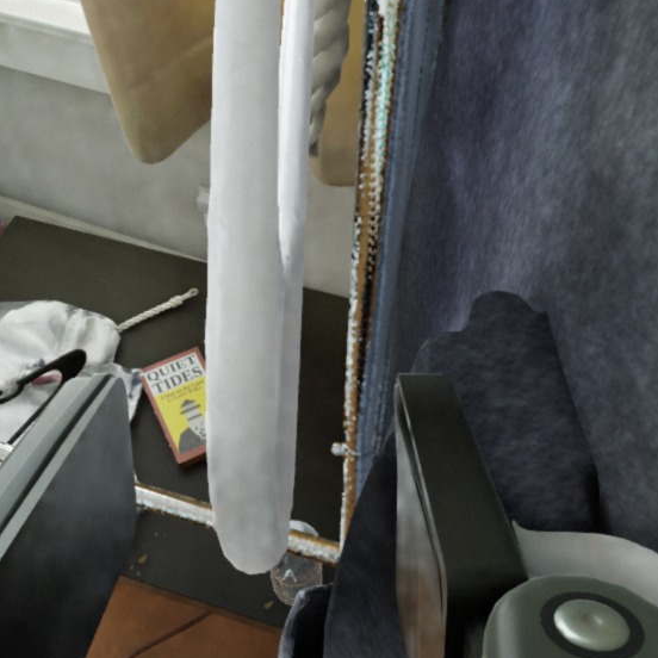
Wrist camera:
The estimated depth of the black empty hanger seen at [68, 360] from the camera is 96.5 cm.
The estimated depth of pixel [609, 340] from the camera is 8.3 cm.
The estimated depth of pixel [330, 357] from the camera is 127.1 cm.
